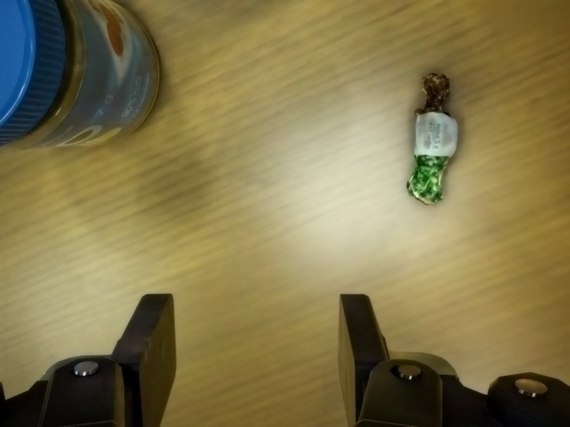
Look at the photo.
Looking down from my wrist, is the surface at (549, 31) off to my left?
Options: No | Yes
No
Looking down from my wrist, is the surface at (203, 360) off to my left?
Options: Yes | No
Yes
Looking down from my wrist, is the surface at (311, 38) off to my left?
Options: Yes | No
No
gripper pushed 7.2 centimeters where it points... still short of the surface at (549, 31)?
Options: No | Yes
Yes
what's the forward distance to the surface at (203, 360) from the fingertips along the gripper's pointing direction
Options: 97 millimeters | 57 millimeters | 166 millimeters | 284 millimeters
166 millimeters
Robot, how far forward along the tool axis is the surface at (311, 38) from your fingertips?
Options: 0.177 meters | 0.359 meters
0.177 meters
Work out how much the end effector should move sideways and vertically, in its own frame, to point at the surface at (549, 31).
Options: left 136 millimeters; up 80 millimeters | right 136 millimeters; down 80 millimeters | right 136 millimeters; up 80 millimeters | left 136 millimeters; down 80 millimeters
right 136 millimeters; up 80 millimeters
